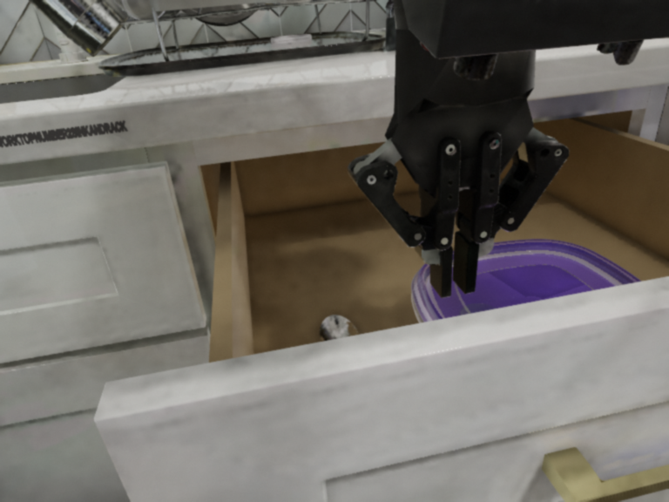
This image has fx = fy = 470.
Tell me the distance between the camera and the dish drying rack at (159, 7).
512 millimeters.

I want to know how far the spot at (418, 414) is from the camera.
193 millimeters.

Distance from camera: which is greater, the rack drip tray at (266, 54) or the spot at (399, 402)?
The rack drip tray at (266, 54).

